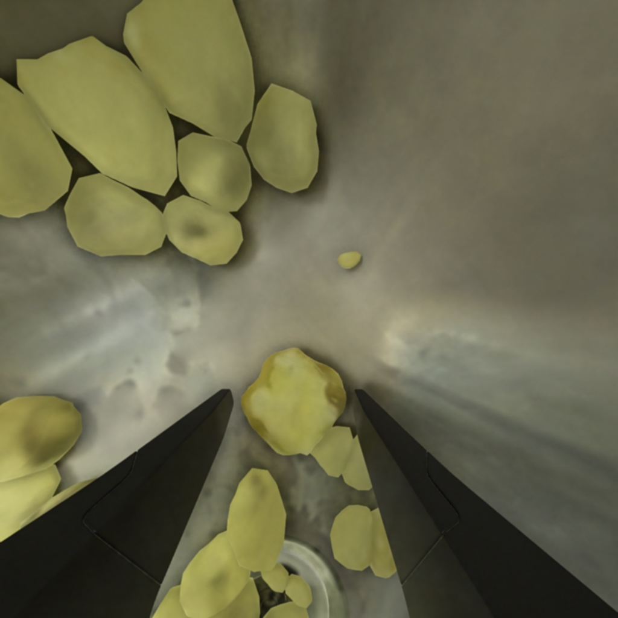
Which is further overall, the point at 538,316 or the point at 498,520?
the point at 538,316

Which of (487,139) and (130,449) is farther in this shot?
(130,449)

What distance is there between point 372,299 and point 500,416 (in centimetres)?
7.2

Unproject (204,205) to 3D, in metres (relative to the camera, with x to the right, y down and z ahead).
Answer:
(-0.047, -0.047, 0.090)

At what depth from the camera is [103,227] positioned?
2.89 inches

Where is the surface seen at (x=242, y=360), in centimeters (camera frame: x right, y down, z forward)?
(-3.5, 2.7, 10.5)

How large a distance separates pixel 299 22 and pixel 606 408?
14.8cm

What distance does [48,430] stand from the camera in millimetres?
84

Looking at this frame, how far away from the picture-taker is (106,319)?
3.84 inches

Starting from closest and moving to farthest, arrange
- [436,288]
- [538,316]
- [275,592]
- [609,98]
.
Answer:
1. [609,98]
2. [538,316]
3. [436,288]
4. [275,592]

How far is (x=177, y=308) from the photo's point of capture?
103 millimetres

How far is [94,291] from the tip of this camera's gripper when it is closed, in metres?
0.105

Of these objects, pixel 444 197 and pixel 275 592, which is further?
pixel 275 592

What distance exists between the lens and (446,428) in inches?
3.87

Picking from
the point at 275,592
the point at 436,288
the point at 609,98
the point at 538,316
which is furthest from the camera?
the point at 275,592

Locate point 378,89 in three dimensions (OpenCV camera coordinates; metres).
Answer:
(0.023, -0.071, 0.064)

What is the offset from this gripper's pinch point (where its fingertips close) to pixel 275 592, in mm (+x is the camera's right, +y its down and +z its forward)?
(-10, 109, 12)

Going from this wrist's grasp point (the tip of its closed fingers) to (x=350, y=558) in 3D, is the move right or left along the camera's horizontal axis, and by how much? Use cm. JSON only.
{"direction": "right", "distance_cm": 2.6}

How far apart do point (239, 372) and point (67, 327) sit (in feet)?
0.269

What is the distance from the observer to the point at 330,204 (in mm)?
97

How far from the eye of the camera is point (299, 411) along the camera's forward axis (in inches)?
3.25

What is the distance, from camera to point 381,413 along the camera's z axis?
2.84 inches

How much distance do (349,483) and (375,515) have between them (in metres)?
0.024

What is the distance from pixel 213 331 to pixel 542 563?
0.389 ft

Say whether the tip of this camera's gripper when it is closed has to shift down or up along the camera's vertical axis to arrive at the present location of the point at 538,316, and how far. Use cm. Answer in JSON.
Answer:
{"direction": "up", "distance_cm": 3.7}

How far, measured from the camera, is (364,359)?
10.6cm
